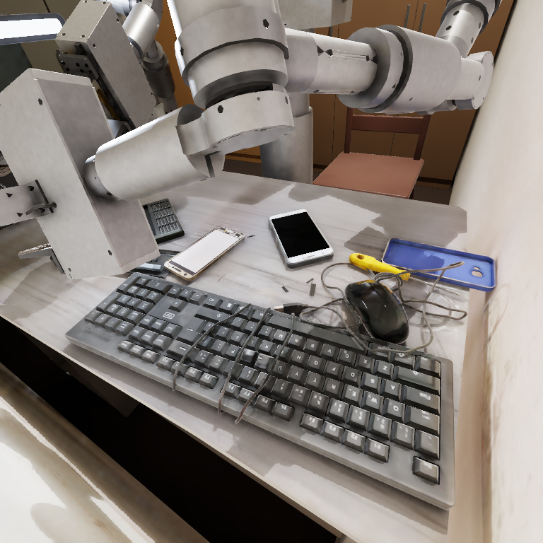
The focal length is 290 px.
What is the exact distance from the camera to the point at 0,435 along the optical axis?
0.25 meters

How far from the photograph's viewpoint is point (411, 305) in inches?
14.70

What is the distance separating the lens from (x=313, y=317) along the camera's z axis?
37.3cm

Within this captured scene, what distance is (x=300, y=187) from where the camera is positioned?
0.66 meters

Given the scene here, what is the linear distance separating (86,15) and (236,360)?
478 mm

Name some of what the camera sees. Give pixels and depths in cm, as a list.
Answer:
- black computer mouse (365,298): 34.4 cm
- black keyboard (141,323): 35.8 cm
- black usb cable (297,309): 37.5 cm
- yellow screwdriver (357,261): 42.9 cm
- white phone (291,225): 51.8 cm

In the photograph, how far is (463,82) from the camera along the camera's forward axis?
29.3 cm

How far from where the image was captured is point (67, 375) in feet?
3.92

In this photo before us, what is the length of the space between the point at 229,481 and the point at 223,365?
30.70 inches

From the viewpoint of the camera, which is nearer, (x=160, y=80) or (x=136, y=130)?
(x=136, y=130)

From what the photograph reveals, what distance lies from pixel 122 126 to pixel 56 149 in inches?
11.70

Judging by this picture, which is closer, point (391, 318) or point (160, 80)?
point (391, 318)

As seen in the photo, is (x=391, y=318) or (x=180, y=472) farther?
(x=180, y=472)

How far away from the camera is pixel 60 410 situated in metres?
1.08

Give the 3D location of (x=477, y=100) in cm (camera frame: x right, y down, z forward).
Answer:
(25.8, -21.4, 35.8)

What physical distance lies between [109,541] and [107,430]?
3.266 feet

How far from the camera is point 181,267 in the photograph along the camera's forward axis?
1.511ft

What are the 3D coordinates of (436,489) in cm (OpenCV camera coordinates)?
(12.4, 16.4, 21.5)
